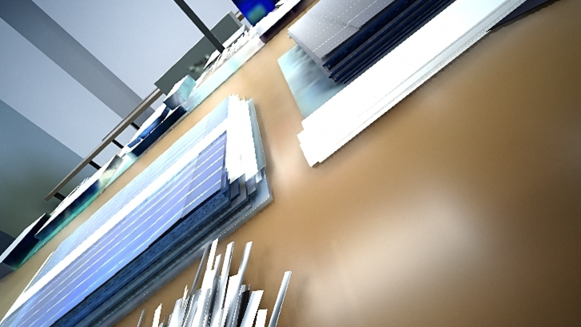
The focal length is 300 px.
Question: How far off is point 537,227 from the white strips located at 337,113?
A) 5.6 centimetres
B) 22.4 centimetres
C) 11.2 centimetres
D) 2.8 centimetres
Answer: C

Question: What's the distance to the white strips located at 337,113 from the camera position?
A) 17.7 centimetres
B) 51.8 centimetres
C) 36.2 centimetres
D) 25.3 centimetres
Answer: A

Question: Let me know the depth of point 537,227.
A) 3.9 centimetres
B) 8.3 centimetres
Answer: B

Question: Give me the range from the camera to point 499,129.
A) 20.3 centimetres
B) 36.9 centimetres
C) 11.2 centimetres
Answer: C

Question: If I'm looking through this camera, how far away is point 467,238?
A) 2.0 centimetres
B) 4.3 centimetres
C) 9.2 centimetres
Answer: C

Question: Straight-line distance, point 499,129 to point 372,151?
A) 5.4 centimetres
B) 2.6 centimetres
Answer: A

